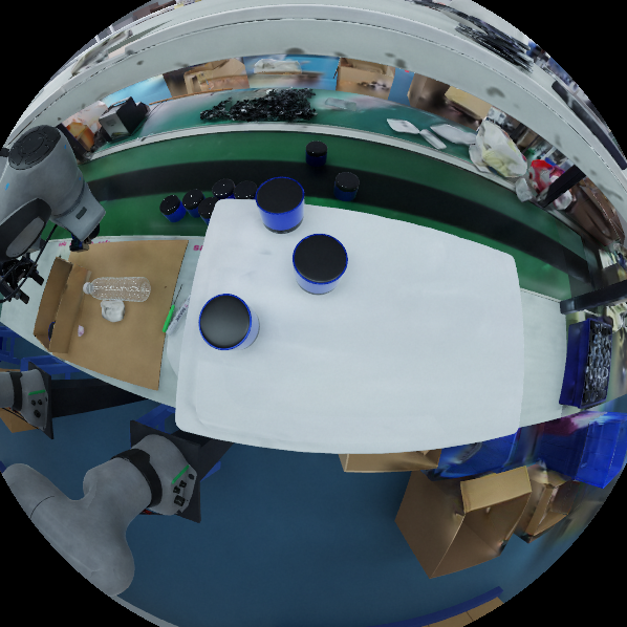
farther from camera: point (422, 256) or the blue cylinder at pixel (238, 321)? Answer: point (422, 256)
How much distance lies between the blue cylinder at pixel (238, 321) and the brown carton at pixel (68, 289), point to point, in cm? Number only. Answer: 63.0
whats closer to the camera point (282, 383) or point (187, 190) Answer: point (282, 383)
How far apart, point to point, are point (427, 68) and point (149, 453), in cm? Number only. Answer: 69.0
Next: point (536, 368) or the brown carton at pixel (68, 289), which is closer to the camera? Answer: brown carton at pixel (68, 289)
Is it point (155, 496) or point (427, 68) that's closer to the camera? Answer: point (427, 68)
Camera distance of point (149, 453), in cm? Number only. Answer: 34.3
